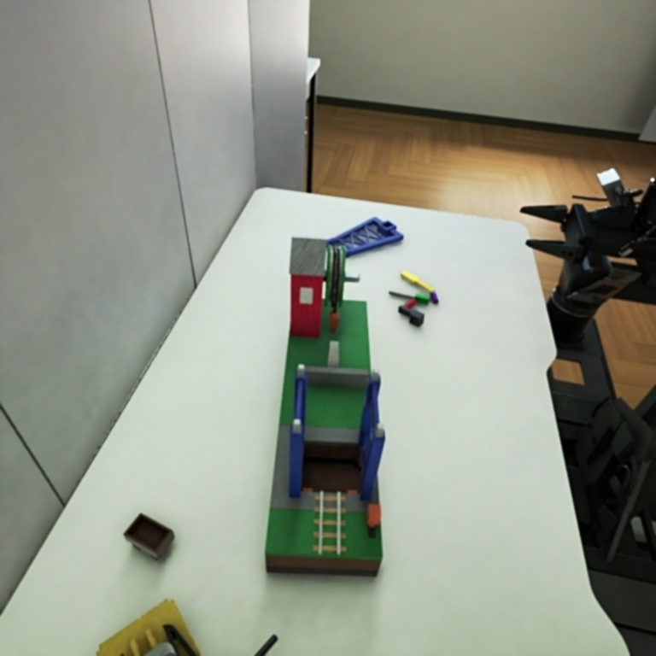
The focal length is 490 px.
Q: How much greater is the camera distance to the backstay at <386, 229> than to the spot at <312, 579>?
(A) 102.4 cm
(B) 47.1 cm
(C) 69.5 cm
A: B
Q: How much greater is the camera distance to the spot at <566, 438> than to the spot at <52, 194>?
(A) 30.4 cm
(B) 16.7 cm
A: A
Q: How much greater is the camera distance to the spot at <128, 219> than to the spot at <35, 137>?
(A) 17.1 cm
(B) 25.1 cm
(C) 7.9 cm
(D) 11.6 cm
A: A
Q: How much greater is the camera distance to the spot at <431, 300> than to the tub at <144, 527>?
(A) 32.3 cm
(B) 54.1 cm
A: A
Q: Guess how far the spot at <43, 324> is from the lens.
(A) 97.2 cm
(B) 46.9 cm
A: B
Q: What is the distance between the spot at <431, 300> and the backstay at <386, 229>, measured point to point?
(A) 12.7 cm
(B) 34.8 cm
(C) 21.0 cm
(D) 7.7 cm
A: C
